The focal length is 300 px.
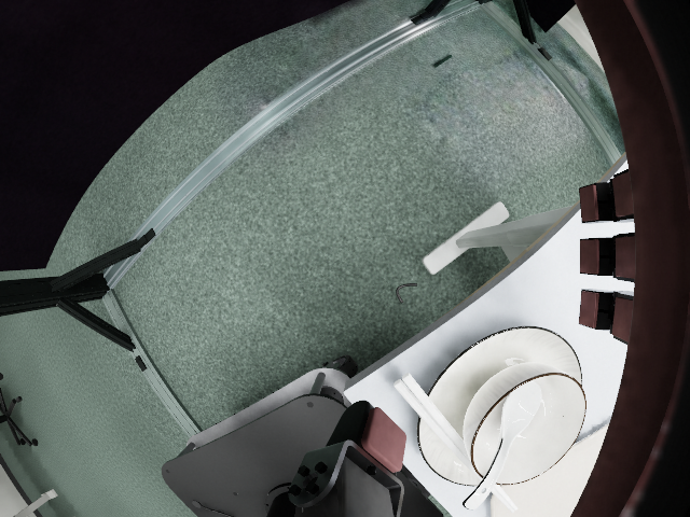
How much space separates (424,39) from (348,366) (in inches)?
45.03

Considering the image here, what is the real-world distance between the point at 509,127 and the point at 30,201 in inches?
73.28

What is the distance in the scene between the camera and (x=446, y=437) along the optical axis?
8.88 inches

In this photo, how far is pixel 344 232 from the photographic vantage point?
915 millimetres

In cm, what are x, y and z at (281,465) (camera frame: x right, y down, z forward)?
(-13.4, 44.2, 53.0)

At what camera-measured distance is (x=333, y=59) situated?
908 millimetres

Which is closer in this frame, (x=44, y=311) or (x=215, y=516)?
(x=215, y=516)

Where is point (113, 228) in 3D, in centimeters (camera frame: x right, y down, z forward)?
(-94.5, -12.1, 98.1)

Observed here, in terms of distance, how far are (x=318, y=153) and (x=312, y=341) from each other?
0.597 metres

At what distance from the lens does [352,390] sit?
27.0 cm

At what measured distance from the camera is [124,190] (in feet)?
3.198

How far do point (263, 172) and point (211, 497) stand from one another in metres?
0.967

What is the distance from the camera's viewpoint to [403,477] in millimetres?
511

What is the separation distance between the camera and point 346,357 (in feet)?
2.793

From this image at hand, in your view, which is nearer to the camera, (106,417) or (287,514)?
(287,514)

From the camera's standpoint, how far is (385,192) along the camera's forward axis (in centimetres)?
90.4

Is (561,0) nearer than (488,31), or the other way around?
(561,0)
